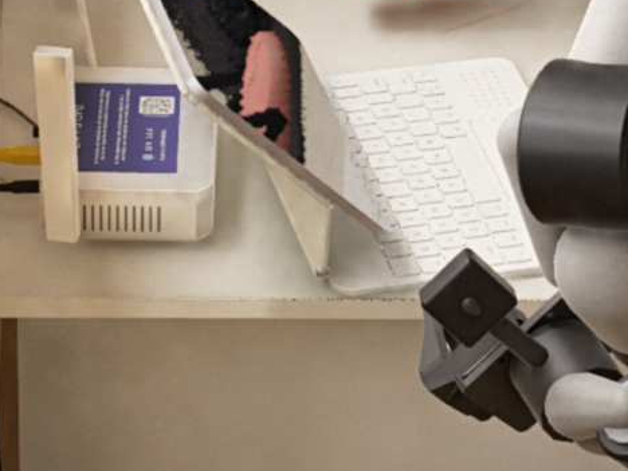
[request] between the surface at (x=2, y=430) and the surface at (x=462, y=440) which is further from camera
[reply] surface at (x=2, y=430)
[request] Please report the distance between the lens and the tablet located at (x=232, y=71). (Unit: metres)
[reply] 3.00
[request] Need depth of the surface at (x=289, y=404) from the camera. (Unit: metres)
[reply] 3.11
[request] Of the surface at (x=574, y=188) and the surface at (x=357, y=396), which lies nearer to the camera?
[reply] surface at (x=574, y=188)
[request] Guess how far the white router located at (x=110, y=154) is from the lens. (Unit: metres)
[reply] 3.08
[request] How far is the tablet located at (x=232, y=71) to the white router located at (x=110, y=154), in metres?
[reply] 0.12
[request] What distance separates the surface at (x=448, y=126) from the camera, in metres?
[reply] 3.18
